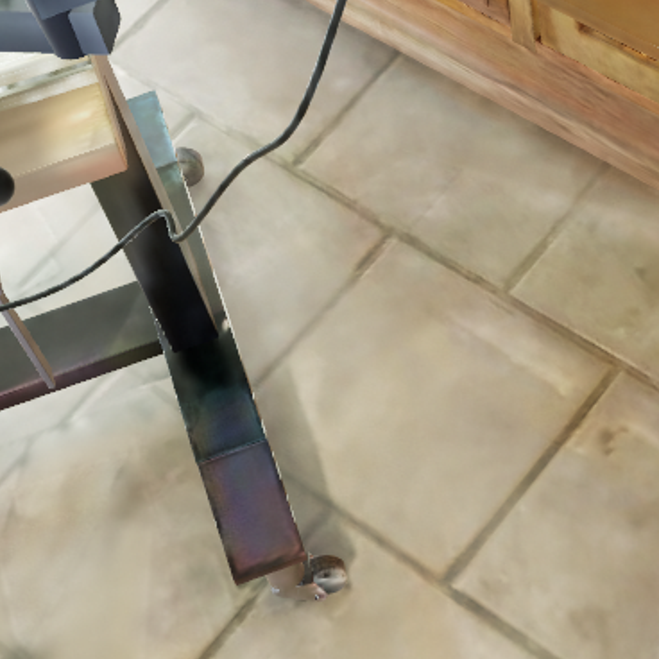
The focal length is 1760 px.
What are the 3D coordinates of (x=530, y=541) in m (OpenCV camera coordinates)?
(0.203, 0.214, 1.766)

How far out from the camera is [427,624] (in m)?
1.740

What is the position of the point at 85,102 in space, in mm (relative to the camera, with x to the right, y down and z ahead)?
(-155, -144, 1128)

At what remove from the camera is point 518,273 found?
6.343 feet

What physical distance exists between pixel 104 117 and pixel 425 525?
2.595 feet

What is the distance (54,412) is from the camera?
1.940 m

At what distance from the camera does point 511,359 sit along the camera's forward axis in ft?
6.163

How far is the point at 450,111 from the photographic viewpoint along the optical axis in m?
2.065

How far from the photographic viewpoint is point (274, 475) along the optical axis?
5.542 ft

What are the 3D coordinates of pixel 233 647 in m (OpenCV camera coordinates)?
(-0.094, 0.315, 1.763)

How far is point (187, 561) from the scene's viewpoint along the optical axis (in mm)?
1820

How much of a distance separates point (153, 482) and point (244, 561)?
0.245 meters

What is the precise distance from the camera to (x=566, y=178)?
198.8cm

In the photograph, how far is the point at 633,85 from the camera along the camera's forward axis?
1841mm

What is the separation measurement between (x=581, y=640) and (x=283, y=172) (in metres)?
0.671
